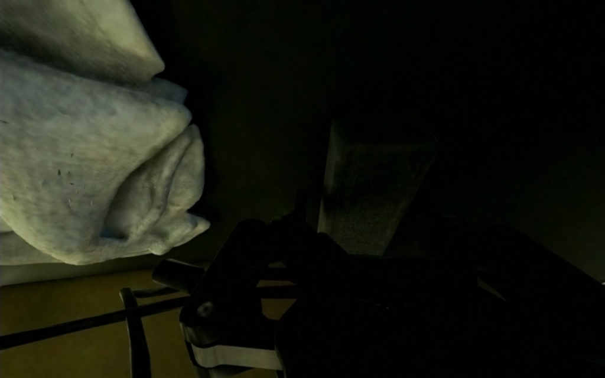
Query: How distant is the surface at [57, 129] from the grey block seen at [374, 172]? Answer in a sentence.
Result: I get 13.9 cm.
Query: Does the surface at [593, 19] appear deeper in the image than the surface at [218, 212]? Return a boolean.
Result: False
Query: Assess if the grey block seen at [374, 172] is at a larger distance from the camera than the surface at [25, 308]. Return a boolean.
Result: False
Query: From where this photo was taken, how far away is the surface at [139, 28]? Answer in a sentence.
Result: The camera is 9.2 cm from the surface at [139, 28].
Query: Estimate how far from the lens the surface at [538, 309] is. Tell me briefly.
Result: Depth: 9.6 cm.
